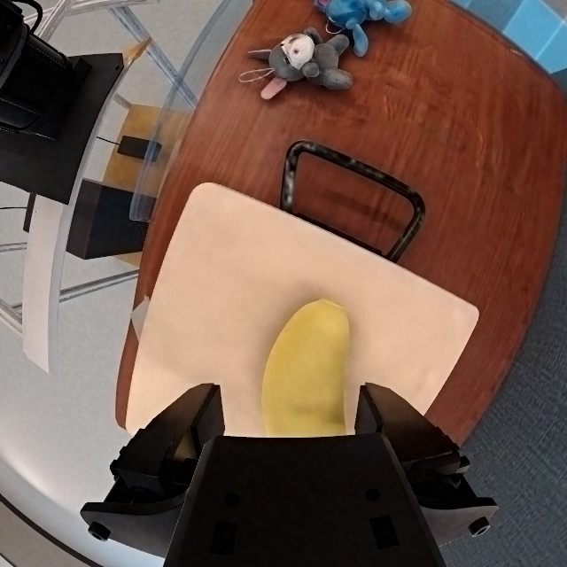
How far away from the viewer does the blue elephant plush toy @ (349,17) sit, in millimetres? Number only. 153
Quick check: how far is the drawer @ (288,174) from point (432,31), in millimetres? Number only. 244
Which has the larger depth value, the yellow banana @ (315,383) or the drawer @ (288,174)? drawer
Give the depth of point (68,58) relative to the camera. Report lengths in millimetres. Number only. 148
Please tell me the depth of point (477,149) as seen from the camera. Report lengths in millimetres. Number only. 193
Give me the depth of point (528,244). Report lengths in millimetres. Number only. 206
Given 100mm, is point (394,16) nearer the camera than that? no
